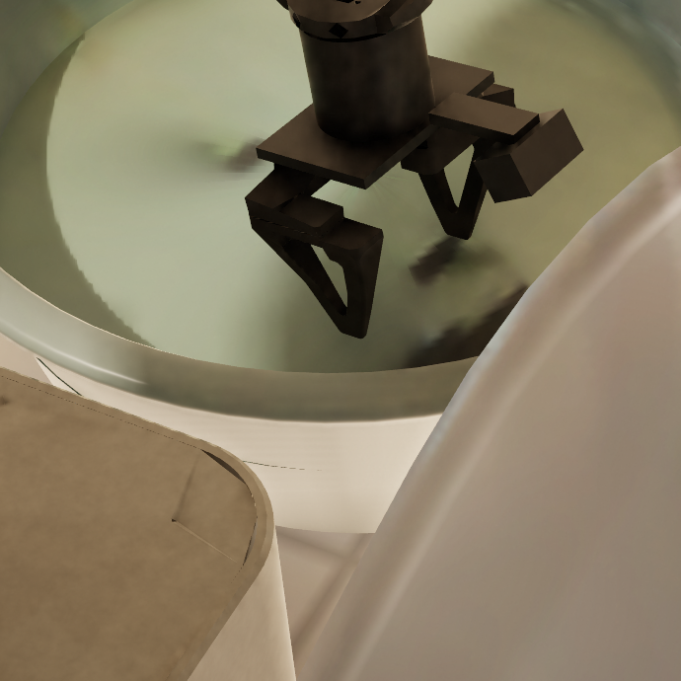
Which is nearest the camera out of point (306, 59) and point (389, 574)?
point (389, 574)
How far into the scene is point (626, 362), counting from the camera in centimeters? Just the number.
53
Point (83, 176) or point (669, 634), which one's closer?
point (669, 634)
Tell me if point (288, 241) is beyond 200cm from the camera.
no
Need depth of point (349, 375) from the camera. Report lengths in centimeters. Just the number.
112
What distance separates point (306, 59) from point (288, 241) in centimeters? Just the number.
9
